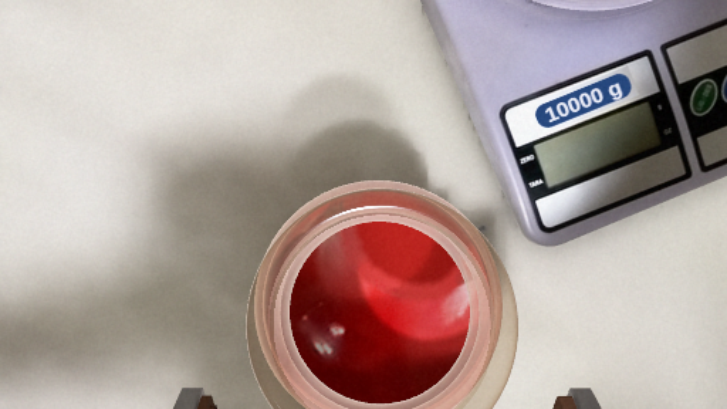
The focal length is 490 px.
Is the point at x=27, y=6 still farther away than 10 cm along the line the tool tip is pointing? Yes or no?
Yes.
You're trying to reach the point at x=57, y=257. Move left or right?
Left.
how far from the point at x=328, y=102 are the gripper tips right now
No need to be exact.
14 cm.
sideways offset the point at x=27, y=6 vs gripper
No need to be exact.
17 cm left.
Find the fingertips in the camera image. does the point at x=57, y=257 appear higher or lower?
Higher.
